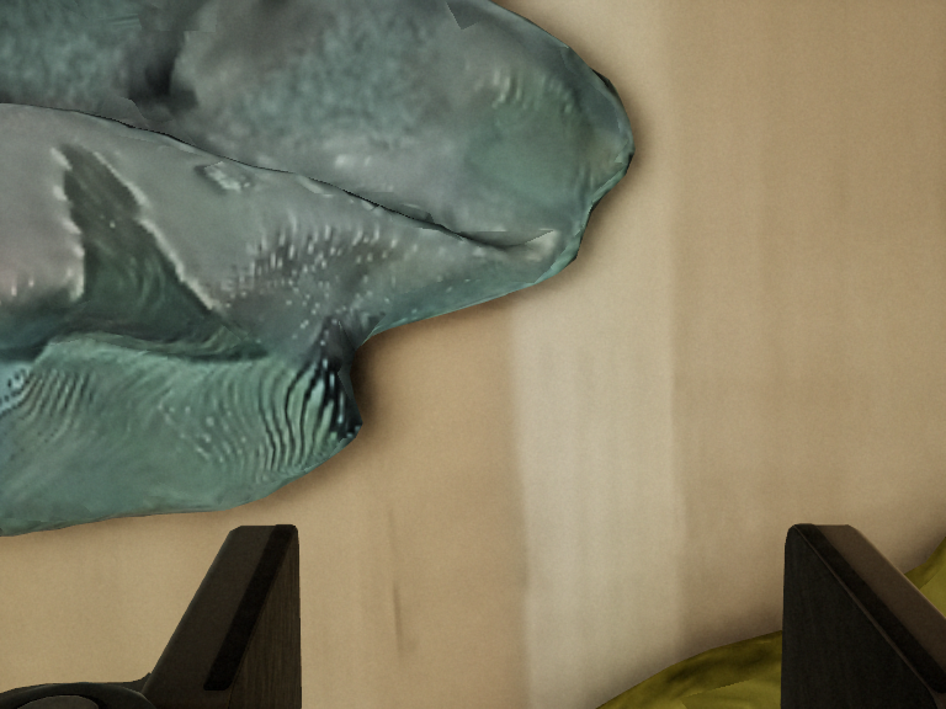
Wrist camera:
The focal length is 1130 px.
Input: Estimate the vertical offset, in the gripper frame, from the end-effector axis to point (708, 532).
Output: The up/down move of the end effector in its own frame that lines it up with point (708, 532) is 1.6 centimeters down.
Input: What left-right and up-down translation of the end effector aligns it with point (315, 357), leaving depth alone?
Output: The offset is 3.2 centimeters to the left and 1.3 centimeters up.
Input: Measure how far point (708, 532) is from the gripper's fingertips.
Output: Close to 8.3 centimeters.
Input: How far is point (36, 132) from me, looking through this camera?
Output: It's about 17.9 centimeters away.
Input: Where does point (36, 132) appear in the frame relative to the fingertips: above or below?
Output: In the frame, point (36, 132) is above the fingertips.
